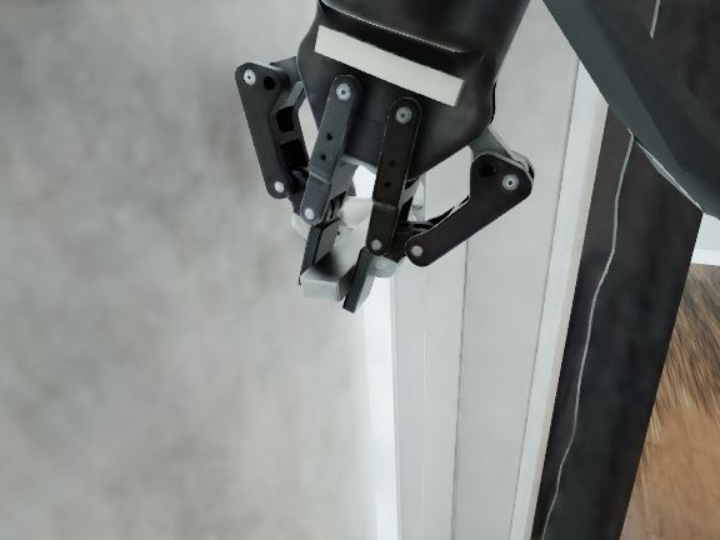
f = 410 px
1. At what distance from the camera does the surface at (706, 533) appear? Report lengths in m.
0.973
2. Measure the straight-line distance from the surface at (104, 324) to the surface at (706, 533). Report lengths in m.
1.384
3. Tell me how far it is between the surface at (111, 399) and the surface at (109, 334). Report lengths in m.
0.027
4. quick check: the surface at (584, 200) or the surface at (111, 399) closer to cam?
surface at (111, 399)
5. Does the surface at (104, 324) lie beyond 0.3 meters of the camera? Write 1 for yes and 0 for no.
0
6. Any idea how far the surface at (479, 398) is from the surface at (145, 414)? Report lengths in m.
0.297
7. Camera distance of the surface at (109, 334)? Report lengths in m.
0.158
8. which one is more distant the surface at (479, 398) or the surface at (145, 414)
surface at (479, 398)
